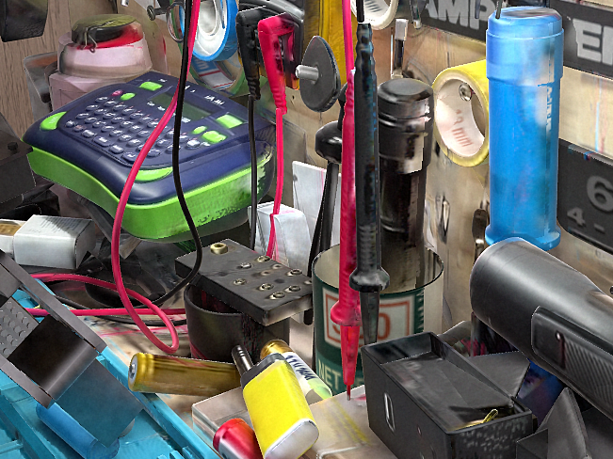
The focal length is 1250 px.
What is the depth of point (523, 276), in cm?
48.3
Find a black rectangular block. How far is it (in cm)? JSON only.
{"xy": [267, 294], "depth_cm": 59.2}
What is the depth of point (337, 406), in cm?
52.5
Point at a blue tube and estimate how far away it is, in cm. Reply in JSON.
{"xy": [532, 95], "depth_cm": 49.1}
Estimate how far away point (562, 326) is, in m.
0.442
